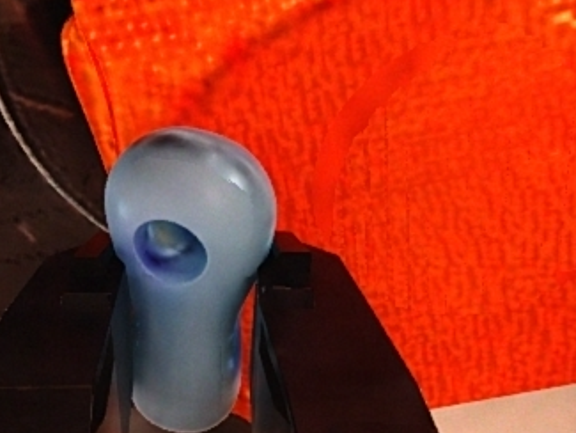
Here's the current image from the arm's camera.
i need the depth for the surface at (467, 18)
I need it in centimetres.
Its depth is about 12 cm.

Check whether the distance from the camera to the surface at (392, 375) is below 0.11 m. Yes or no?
yes

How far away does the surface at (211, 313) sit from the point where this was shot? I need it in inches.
The camera is 4 in from the surface at (211, 313).

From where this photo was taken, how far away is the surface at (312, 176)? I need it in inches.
Looks like 5 in.

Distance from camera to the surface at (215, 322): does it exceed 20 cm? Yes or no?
no

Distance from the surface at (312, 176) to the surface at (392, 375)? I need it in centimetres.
About 6 cm apart.

